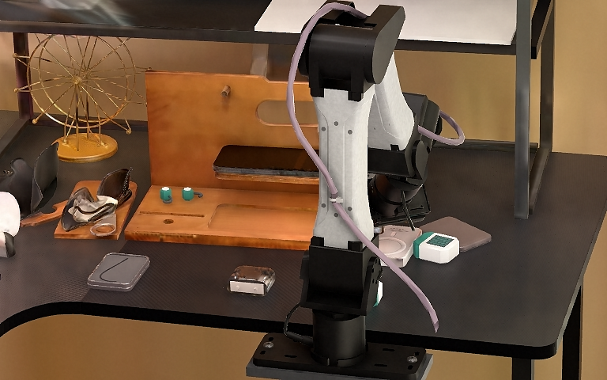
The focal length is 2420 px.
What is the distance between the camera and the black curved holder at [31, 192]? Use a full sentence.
From the lens, the black curved holder at [31, 192] is about 3.36 m away.
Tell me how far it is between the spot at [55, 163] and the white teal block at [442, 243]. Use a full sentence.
The real-world distance between the spot at [55, 163] and the white teal block at [442, 243] is approximately 0.60 m.
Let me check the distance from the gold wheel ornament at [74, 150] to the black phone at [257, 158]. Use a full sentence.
From the gold wheel ornament at [74, 150] to the black phone at [257, 158] it is 0.35 m.
